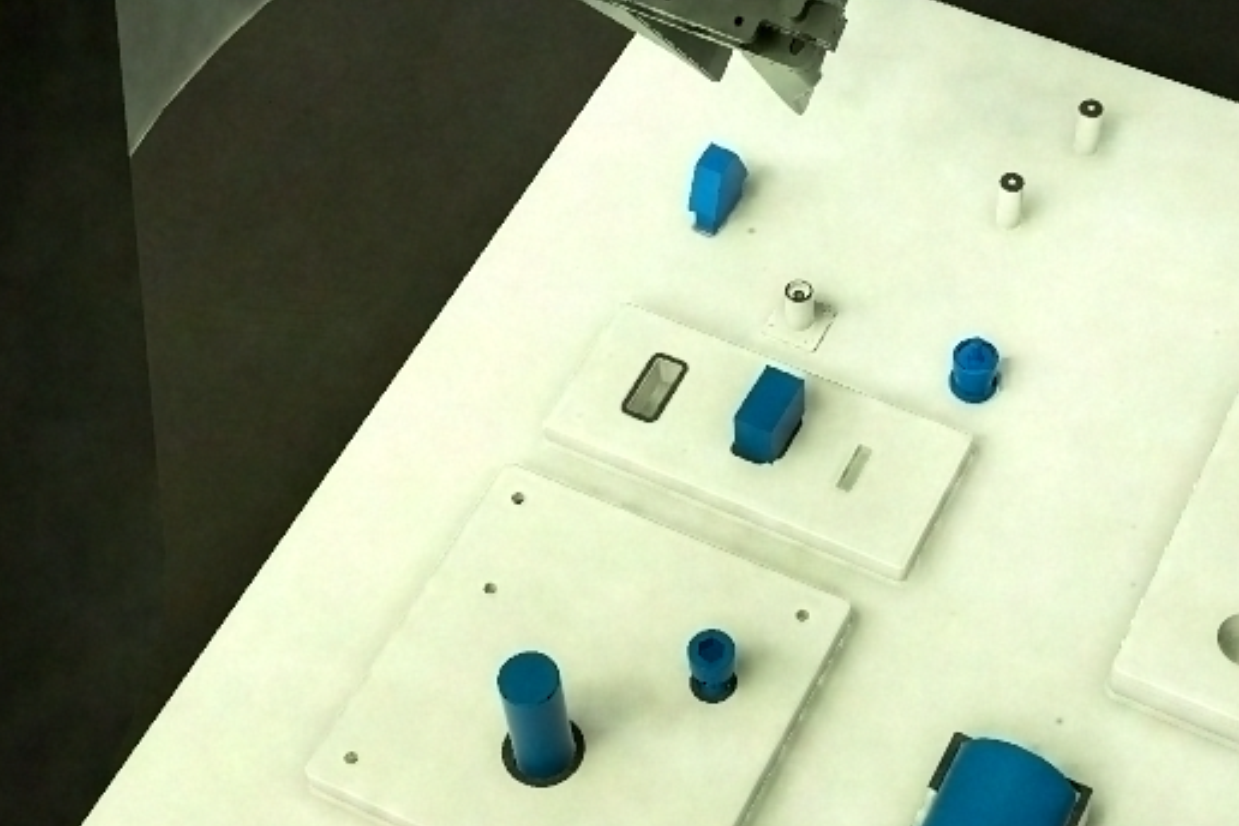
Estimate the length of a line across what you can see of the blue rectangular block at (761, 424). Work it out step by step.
Real size ~ 2.6 cm
Endpoints: (745, 453), (792, 375)
Apparent size = sqrt((792 - 745)**2 + (453 - 375)**2) = 91 px
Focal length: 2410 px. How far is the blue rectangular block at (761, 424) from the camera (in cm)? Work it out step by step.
Depth = focal length * real size / apparent size = 2410 * 2.6 / 91 = 68.9 cm
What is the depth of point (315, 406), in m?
0.73
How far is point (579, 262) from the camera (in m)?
0.75
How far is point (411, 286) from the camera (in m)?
0.75
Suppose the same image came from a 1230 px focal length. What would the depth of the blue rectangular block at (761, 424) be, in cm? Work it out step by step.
Depth = focal length * real size / apparent size = 1230 * 2.6 / 91 = 35.1 cm
